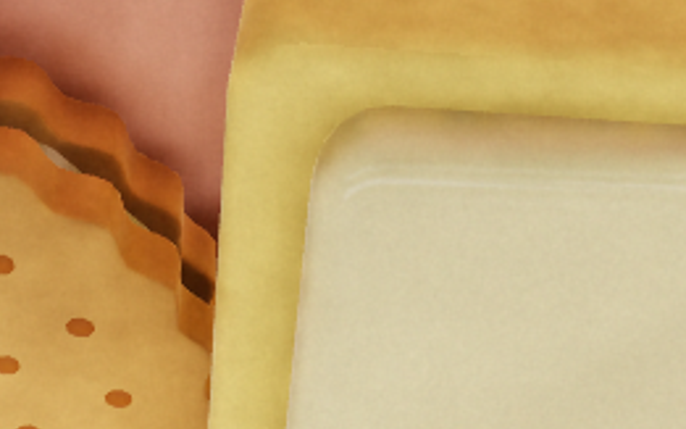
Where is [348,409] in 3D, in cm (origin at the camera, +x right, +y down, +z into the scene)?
(0.0, 1.0, 10.2)

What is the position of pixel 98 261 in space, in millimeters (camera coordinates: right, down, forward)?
(-15, 3, 118)

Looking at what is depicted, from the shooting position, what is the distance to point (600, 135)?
92 millimetres

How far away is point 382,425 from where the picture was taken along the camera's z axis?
0.10 m

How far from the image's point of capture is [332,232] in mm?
93

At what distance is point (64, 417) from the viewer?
12.8cm

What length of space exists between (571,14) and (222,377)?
0.094 feet

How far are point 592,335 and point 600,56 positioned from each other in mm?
15

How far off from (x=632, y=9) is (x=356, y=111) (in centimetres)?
1.4

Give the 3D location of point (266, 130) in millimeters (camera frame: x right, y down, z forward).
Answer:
(-4, -4, 93)

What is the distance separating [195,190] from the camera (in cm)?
12.9

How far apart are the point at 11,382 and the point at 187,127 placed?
20 mm

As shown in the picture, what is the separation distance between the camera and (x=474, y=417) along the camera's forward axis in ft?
0.34

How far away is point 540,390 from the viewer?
3.99 inches

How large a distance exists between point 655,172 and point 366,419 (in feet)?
0.07

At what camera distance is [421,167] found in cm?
9.1

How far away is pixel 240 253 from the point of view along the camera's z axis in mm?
99
